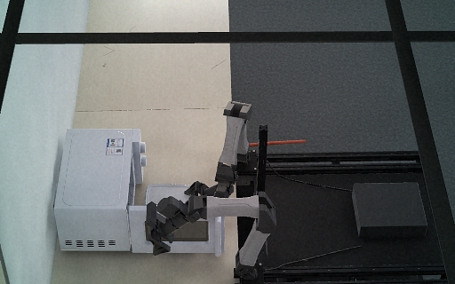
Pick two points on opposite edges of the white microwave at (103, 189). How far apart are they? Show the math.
Actual size ≈ 48.9 cm
Edges: (103, 128), (103, 251)
Size in pixels = 251 - 128 = 123 px
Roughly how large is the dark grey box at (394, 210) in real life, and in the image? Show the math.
Actual size ≈ 26.9 cm
Edges: (354, 210), (423, 210)
Size in pixels = 423 - 354 = 69 px
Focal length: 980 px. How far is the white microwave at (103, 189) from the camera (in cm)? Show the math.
Distance from the camera = focal length · actual size / size in pixels = 980 · 48.9 / 123 = 389.6 cm
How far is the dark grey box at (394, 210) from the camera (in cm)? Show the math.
Distance from the camera = focal length · actual size / size in pixels = 980 · 26.9 / 69 = 382.1 cm
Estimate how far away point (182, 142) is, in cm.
418.3
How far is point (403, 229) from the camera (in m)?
3.77
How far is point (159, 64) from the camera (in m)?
4.55
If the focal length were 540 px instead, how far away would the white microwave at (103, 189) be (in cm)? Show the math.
Distance from the camera = focal length · actual size / size in pixels = 540 · 48.9 / 123 = 214.7 cm
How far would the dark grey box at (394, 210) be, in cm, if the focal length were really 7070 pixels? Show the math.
Distance from the camera = focal length · actual size / size in pixels = 7070 · 26.9 / 69 = 2756.3 cm
